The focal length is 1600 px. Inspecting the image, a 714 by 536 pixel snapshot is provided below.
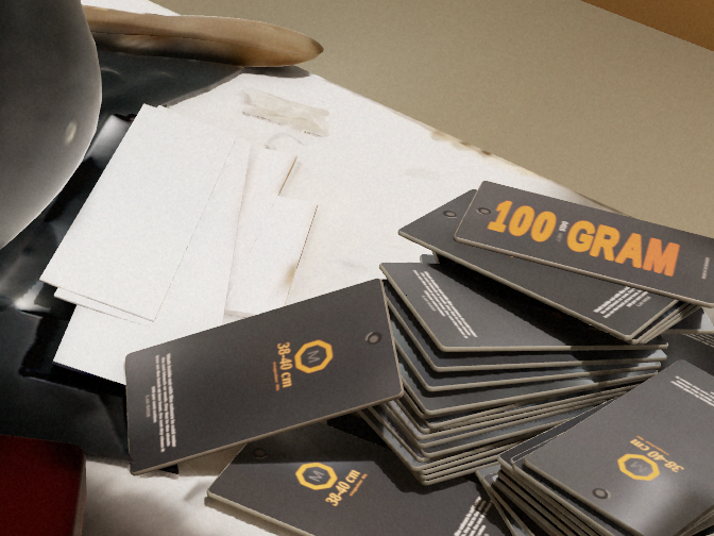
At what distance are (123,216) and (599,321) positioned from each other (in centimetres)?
19.7

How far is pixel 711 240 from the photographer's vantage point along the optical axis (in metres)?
0.566

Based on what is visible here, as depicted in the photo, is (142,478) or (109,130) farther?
(109,130)

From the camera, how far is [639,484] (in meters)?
0.474

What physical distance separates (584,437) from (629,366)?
4.7 cm

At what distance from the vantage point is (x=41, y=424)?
1.679 ft

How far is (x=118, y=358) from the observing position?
0.537 m

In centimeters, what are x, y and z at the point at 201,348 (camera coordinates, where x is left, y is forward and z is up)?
(5.1, 52.6, -2.6)

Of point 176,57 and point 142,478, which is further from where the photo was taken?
point 176,57

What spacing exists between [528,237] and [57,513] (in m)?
0.189

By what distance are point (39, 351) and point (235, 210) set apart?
0.123 m

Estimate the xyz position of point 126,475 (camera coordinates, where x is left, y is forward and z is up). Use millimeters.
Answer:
(72, 502, -65)

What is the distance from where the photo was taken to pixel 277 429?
49.5 centimetres

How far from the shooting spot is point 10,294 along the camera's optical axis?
571 millimetres

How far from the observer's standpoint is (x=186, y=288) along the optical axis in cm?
58.3

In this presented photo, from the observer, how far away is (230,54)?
0.752 metres

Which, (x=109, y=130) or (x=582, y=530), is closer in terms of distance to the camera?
(x=582, y=530)

